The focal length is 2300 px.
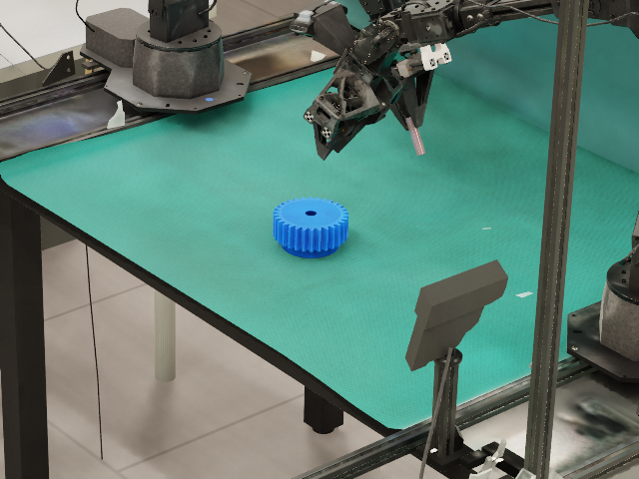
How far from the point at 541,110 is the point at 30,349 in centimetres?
83.6

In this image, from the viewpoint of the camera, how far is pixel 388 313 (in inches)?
111.48

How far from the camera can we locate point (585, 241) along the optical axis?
3.017 m

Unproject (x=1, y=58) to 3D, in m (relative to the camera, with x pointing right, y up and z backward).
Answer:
(-0.491, 0.280, -3.553)

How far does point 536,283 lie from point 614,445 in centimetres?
37.9

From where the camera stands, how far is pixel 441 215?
307.6cm

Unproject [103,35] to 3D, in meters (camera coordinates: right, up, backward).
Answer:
(-0.320, 0.302, -3.401)

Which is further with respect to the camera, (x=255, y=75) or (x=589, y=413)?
(x=255, y=75)

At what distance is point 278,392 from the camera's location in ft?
13.372

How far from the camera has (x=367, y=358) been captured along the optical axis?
273.3cm

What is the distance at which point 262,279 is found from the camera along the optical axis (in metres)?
2.901

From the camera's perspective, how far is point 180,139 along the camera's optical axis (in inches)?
128.68

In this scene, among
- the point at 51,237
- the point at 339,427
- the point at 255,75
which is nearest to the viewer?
the point at 255,75

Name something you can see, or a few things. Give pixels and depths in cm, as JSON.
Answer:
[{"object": "blue gear", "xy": [294, 225], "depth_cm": 293.6}]

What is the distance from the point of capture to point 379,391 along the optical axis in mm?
2666

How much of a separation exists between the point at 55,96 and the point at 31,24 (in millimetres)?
338

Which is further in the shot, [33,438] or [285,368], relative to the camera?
[33,438]

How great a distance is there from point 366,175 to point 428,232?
186 millimetres
